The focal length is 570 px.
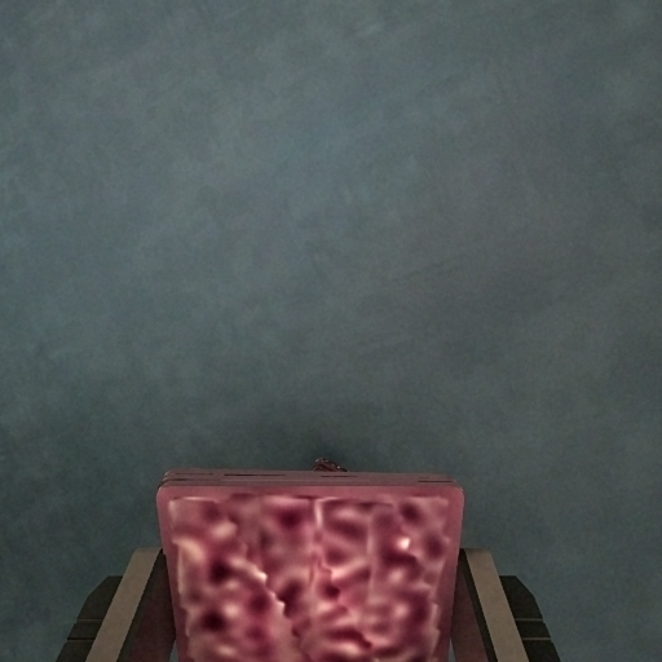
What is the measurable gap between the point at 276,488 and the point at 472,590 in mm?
41

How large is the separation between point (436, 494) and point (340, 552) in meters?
0.023

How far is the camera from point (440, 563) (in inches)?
4.55

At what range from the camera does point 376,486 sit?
10.9 centimetres

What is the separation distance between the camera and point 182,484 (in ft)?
0.359

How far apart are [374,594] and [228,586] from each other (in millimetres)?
30

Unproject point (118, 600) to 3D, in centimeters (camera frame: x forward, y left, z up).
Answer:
(10.4, 3.9, -4.9)

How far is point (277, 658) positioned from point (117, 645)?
0.141ft

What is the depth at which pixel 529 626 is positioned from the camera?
10.4cm

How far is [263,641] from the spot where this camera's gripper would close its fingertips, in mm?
17

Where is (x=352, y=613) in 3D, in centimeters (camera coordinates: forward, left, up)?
(12.0, -0.4, -5.9)

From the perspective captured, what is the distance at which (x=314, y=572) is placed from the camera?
0.116 meters

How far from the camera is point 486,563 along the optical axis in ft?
0.370

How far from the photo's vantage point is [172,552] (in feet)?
0.376

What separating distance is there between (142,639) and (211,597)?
0.020 metres

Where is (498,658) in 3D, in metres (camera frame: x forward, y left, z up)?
(0.093, -0.027, -0.053)

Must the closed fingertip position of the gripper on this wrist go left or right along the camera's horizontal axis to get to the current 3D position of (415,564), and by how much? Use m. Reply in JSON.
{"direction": "right", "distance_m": 0.021}

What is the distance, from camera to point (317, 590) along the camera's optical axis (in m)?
0.118

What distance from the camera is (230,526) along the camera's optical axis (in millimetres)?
112

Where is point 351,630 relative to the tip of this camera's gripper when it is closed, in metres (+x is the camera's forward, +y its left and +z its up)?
(0.001, -0.008, -0.010)

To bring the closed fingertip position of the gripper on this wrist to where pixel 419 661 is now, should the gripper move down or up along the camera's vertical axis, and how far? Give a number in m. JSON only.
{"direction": "down", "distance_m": 0.018}

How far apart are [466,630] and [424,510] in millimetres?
23
